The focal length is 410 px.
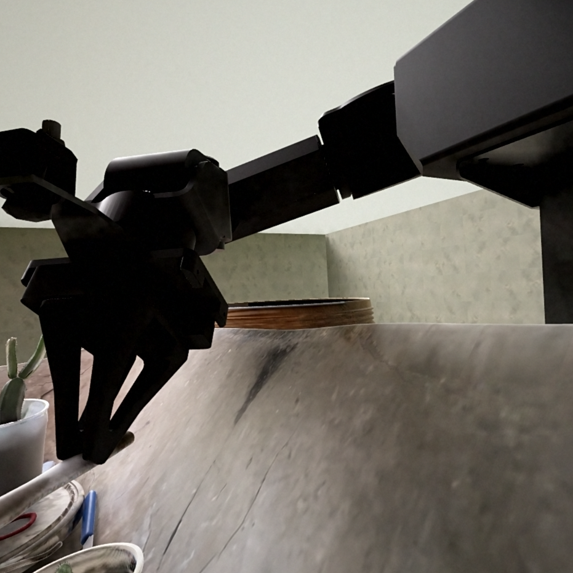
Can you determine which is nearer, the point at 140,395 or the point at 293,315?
the point at 140,395

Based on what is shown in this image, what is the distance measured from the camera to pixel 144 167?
0.273m

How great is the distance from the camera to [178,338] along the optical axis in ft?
0.793

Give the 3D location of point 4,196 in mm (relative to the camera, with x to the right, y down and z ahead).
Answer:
(-120, -38, 177)

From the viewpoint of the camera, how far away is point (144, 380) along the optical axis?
0.232 m

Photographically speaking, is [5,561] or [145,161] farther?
[5,561]

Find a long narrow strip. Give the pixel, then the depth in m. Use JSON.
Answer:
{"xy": [51, 482], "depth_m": 0.175}

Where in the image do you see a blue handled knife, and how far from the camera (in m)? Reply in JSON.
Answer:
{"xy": [90, 501], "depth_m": 0.463}

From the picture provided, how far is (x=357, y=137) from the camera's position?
1.498 feet

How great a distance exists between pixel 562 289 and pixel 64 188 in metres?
0.428

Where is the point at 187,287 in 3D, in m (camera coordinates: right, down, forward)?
(-0.058, 0.000, 0.239)

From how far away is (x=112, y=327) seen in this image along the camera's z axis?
0.202 meters

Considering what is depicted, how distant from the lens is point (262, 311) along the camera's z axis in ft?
2.281

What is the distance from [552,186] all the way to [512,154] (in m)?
0.081

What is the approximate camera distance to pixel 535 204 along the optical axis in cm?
41.6

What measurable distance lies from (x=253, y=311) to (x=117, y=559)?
0.447 metres

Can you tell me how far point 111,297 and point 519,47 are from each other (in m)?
0.326

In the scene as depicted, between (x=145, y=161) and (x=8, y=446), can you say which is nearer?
(x=145, y=161)

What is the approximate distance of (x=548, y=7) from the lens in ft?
0.905
